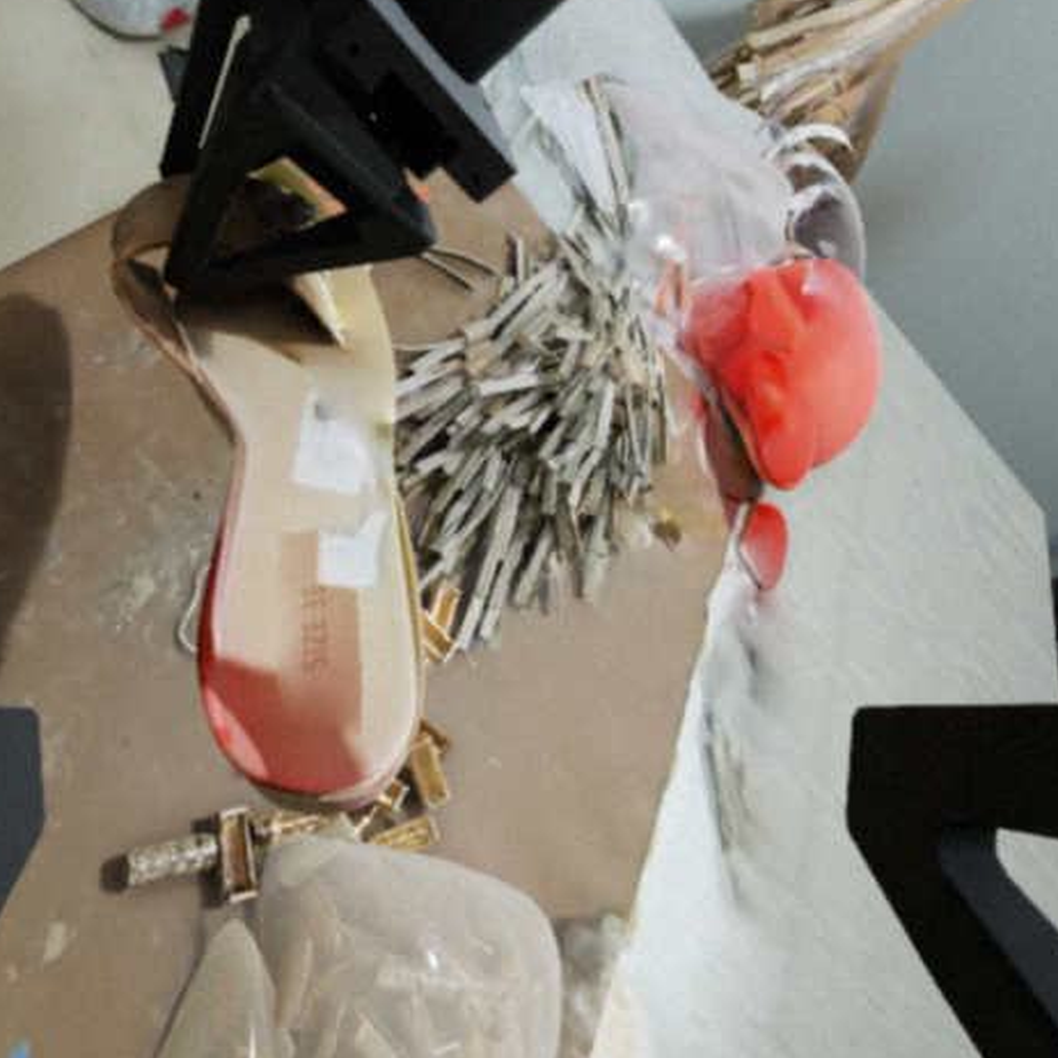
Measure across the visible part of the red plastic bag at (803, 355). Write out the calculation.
True size ≈ 17.3 cm
Opposite edges: (714, 402), (874, 318)
Apparent size = sqrt((874 - 714)^2 + (402 - 318)^2) = 181 px
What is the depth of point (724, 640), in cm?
58.2
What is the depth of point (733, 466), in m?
0.677
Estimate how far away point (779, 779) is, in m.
0.558
